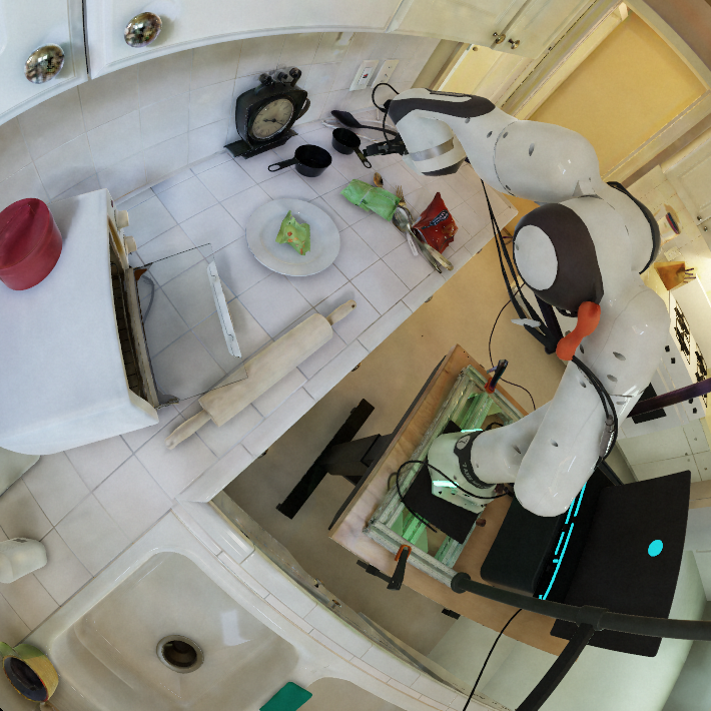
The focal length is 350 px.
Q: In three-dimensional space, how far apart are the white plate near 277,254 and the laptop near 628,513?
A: 94.7 centimetres.
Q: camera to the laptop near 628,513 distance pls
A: 54.1 centimetres.
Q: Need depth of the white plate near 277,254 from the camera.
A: 70.6 centimetres.
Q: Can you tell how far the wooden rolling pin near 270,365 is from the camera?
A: 58.3 centimetres.
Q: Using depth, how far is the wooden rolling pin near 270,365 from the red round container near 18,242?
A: 44.7 centimetres.
